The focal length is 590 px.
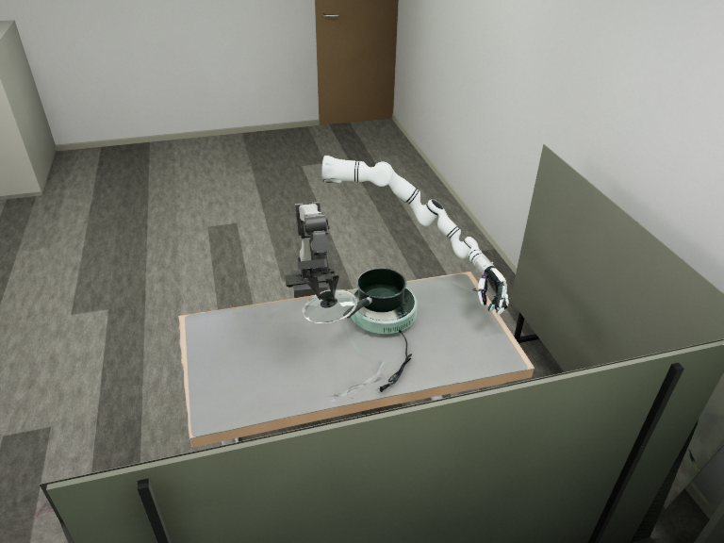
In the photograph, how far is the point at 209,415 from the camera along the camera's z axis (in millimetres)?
1933

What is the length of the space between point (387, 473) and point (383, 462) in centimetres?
5.9

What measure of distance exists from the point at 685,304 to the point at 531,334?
140.9 centimetres

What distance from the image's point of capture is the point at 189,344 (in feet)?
7.201

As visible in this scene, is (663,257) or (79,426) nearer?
(663,257)

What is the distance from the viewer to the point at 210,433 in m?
1.876

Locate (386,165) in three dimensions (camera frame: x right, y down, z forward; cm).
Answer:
(10.1, -42.7, 236.6)

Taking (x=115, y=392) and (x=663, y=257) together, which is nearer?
(x=663, y=257)

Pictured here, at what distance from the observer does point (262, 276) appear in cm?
379.4

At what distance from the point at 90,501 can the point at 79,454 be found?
1557 mm

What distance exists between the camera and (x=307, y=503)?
5.201 feet

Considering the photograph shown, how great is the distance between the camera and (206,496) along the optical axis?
1448mm

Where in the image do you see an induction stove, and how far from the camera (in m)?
[405, 314], 2.227 m

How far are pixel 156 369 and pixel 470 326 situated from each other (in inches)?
69.77

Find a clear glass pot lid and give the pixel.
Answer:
(335,313)

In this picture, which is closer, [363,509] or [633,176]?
[363,509]

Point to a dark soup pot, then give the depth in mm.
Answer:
(381, 284), 2365 mm

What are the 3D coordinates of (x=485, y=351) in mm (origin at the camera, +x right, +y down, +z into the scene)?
(461, 296, 2185)

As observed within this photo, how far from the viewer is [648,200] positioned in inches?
101.18

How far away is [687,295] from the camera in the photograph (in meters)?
1.995
